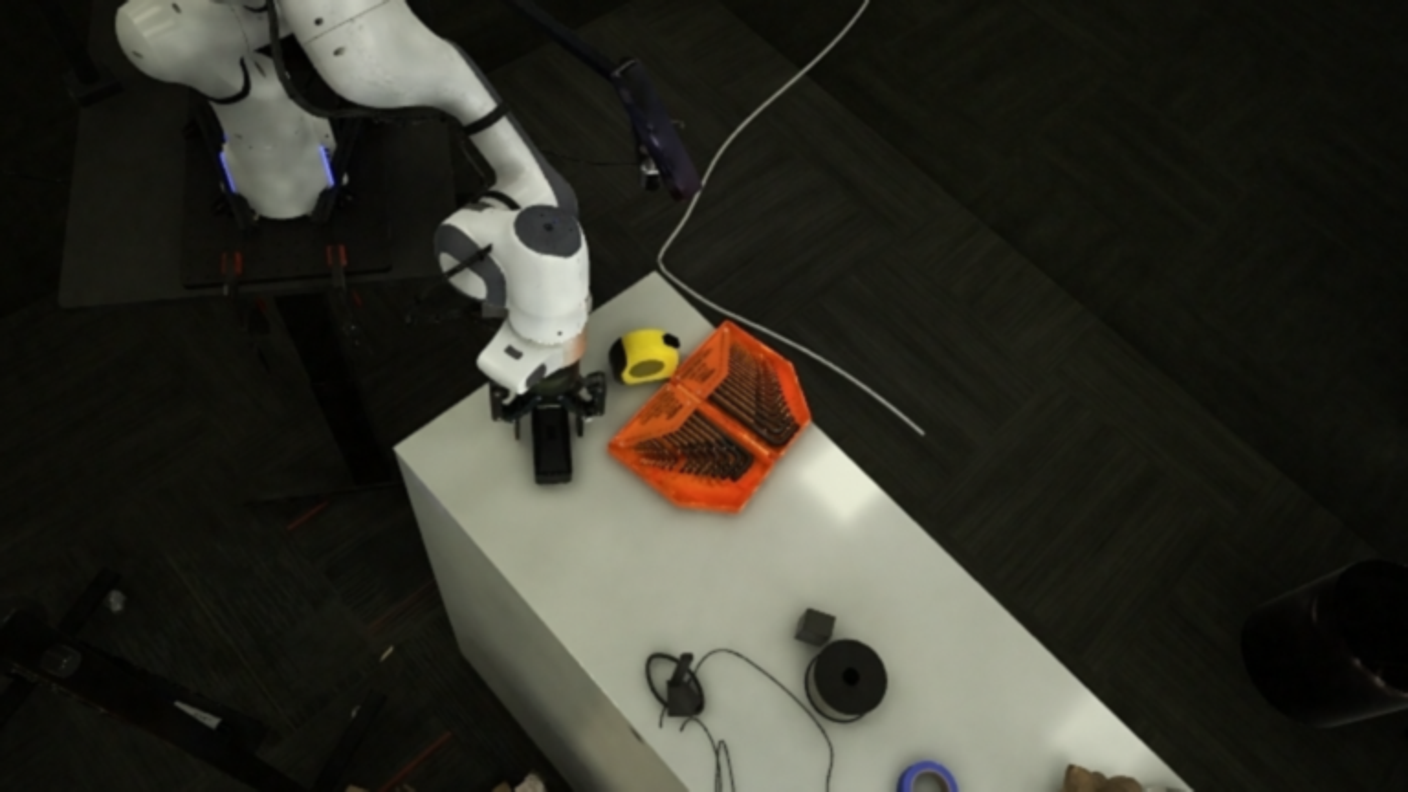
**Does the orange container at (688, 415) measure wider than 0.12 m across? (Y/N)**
Y

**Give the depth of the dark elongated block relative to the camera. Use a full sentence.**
The depth at the dark elongated block is 1.21 m.

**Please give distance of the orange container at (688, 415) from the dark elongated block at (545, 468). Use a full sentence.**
Going straight from the orange container at (688, 415) to the dark elongated block at (545, 468) covers 0.21 m.

